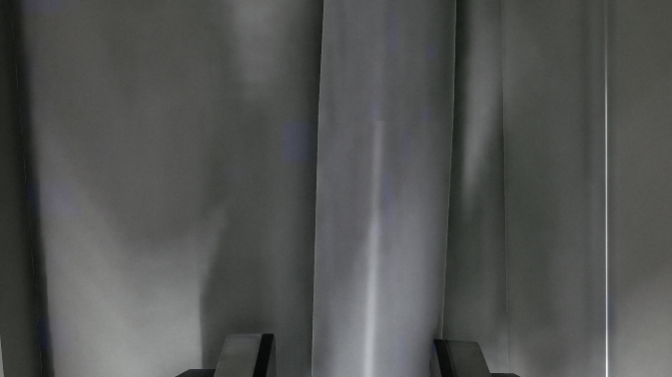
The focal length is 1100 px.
<question>Please report the distance between the lens and point 377,348.</question>
<answer>14.6 cm</answer>
<question>Does point 644,53 lie beyond 7 cm of the camera?</question>
<answer>yes</answer>
<question>Tell me the distance from the camera to point 371,19.</question>
<answer>14.1 cm</answer>
<question>Check: point 573,209 nearer than 6 cm to camera?</question>
<answer>no</answer>
